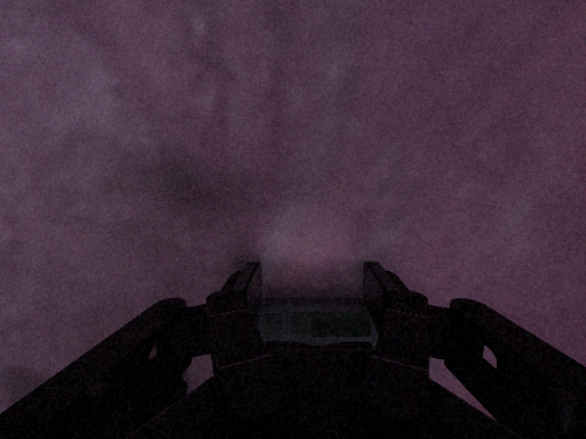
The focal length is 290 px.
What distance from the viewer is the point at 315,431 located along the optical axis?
57mm

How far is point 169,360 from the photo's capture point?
10.3cm

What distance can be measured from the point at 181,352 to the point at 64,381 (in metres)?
0.04

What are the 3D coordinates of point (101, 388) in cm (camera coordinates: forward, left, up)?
(6.7, 4.5, -3.9)

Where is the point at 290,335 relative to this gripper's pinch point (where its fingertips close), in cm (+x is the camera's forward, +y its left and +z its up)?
(0.0, 1.2, -2.8)

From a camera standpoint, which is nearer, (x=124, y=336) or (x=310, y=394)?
(x=310, y=394)

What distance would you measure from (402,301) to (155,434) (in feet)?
0.27

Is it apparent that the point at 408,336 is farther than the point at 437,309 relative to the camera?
No

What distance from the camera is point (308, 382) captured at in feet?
0.23

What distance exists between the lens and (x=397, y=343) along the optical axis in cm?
7.3

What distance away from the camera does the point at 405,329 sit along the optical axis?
0.265 feet

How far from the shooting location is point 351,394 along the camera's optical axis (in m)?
0.07

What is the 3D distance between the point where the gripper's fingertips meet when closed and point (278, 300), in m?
0.02

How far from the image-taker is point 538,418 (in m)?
0.07

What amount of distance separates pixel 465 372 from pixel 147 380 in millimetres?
101

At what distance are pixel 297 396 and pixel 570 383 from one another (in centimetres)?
6.2

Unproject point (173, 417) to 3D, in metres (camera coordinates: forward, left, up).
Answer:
(0.060, 0.025, -0.041)

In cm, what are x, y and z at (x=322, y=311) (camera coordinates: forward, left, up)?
(14.9, -1.5, -4.7)

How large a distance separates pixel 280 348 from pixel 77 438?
0.05 m

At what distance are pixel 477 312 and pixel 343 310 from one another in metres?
0.07

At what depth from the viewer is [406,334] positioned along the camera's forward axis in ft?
0.25

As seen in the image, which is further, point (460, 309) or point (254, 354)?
point (460, 309)

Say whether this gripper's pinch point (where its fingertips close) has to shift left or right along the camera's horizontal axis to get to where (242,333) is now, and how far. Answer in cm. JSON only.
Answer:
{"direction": "left", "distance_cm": 2.4}

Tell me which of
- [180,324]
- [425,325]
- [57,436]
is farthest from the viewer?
[180,324]

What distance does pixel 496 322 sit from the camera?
3.54 inches

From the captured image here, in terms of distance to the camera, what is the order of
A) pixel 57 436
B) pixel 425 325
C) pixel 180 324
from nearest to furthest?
pixel 57 436 → pixel 425 325 → pixel 180 324
